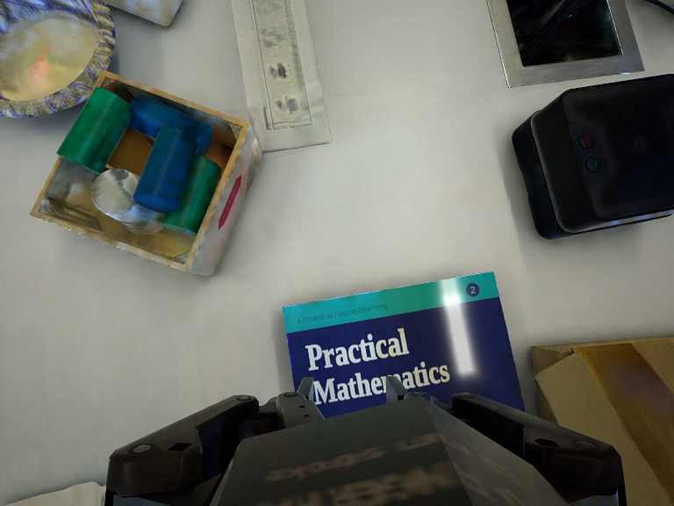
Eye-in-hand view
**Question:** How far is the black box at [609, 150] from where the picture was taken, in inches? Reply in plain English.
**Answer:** The camera sees the black box at [609, 150] at a depth of 10.8 in.

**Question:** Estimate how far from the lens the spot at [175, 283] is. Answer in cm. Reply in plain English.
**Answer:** The distance from the camera to the spot at [175, 283] is 31.3 cm.

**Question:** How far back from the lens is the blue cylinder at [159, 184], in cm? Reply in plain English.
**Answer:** From the viewpoint of this photo, the blue cylinder at [159, 184] is 23.6 cm away.

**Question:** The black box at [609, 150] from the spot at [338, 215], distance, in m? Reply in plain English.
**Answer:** Measured in 3D, the distance from the black box at [609, 150] to the spot at [338, 215] is 0.238 m.

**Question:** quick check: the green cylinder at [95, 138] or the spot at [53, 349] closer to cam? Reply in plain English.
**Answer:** Between the green cylinder at [95, 138] and the spot at [53, 349], the lens is nearest to the green cylinder at [95, 138].

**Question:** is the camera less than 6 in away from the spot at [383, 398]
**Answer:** Nope

